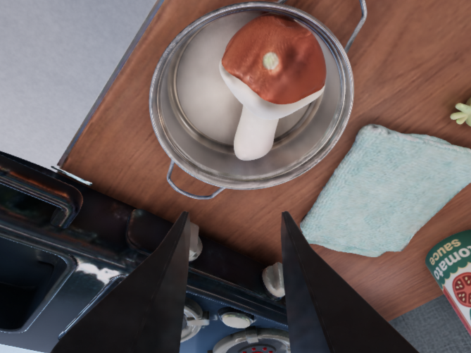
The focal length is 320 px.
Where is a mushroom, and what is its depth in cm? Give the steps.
Position in the image: (278, 78)
Opposite edges: (225, 50), (293, 112)
Apparent span = √((293 - 225)² + (112 - 50)²) = 92 px
Physical span ≈ 4.0 cm
Depth = focal length · physical span / apparent span = 320 · 4.0 / 92 = 13.9 cm
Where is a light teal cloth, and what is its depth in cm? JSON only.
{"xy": [393, 174], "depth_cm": 21.7}
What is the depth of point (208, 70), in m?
0.170
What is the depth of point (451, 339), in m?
0.337
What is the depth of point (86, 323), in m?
0.084
